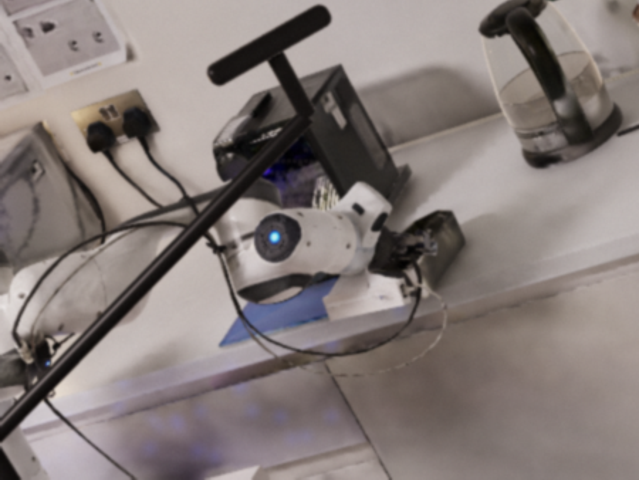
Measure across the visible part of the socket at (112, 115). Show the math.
Real size ≈ 8.4 cm
Endpoints: (107, 99), (122, 143)
Apparent size = √((122 - 107)² + (143 - 99)²) = 46 px
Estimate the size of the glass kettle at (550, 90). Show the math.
Real size ≈ 26.2 cm
Endpoints: (506, 1), (583, 156)
Apparent size = √((583 - 506)² + (156 - 1)²) = 173 px
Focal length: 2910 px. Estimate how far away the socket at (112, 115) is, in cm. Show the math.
Depth = focal length × real size / apparent size = 2910 × 8.4 / 46 = 531.4 cm
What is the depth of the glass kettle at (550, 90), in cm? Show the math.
Depth = focal length × real size / apparent size = 2910 × 26.2 / 173 = 440.7 cm
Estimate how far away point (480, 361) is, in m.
4.29
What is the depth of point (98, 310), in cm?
390.2
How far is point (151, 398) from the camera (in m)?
4.54
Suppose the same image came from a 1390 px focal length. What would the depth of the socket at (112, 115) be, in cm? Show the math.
Depth = focal length × real size / apparent size = 1390 × 8.4 / 46 = 253.8 cm
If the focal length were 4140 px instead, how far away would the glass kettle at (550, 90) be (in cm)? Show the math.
Depth = focal length × real size / apparent size = 4140 × 26.2 / 173 = 627.0 cm
